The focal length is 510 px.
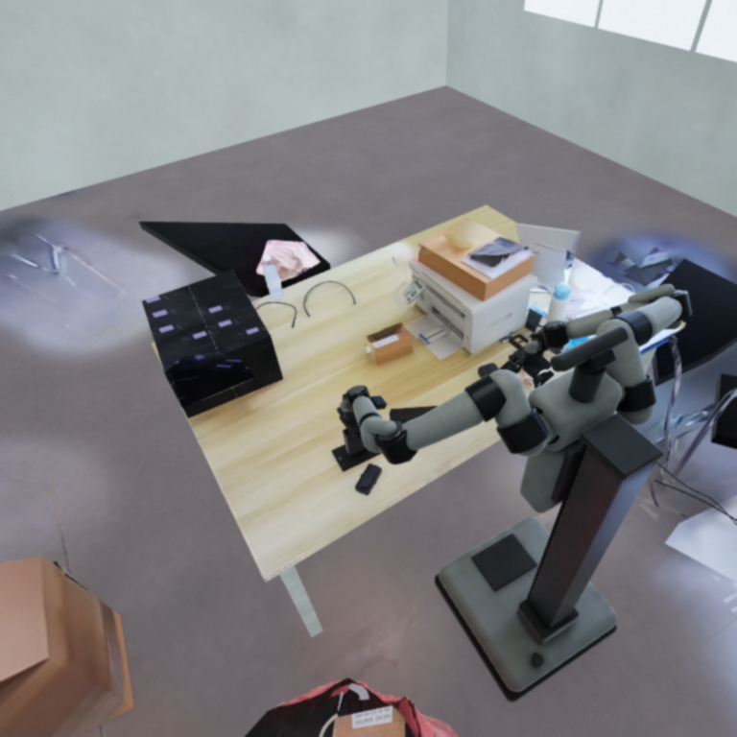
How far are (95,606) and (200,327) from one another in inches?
45.00

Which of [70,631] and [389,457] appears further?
[70,631]

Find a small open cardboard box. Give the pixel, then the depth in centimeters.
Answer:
(380, 350), 195.4 centimeters

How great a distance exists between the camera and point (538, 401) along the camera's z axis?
113.8 centimetres

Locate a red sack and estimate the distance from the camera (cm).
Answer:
[441, 729], 155.2 cm

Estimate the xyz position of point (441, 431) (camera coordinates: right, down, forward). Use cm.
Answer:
(15.8, 13.5, 110.9)

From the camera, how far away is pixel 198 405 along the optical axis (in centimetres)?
186.6

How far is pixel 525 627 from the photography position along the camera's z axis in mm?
1796

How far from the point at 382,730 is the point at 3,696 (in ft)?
3.86

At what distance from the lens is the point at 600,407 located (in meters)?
1.13

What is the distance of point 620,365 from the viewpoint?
3.814 feet

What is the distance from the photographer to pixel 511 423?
109.4 centimetres

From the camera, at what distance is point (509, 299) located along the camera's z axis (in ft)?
6.18

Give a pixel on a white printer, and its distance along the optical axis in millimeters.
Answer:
[440,305], 2006 millimeters

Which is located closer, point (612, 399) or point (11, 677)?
point (612, 399)

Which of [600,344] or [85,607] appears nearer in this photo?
[600,344]

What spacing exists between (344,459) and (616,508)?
827 mm

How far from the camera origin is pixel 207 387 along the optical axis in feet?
5.71

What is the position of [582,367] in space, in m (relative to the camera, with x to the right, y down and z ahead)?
(0.438, -0.003, 1.056)

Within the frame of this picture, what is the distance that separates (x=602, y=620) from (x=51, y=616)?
1.84 meters
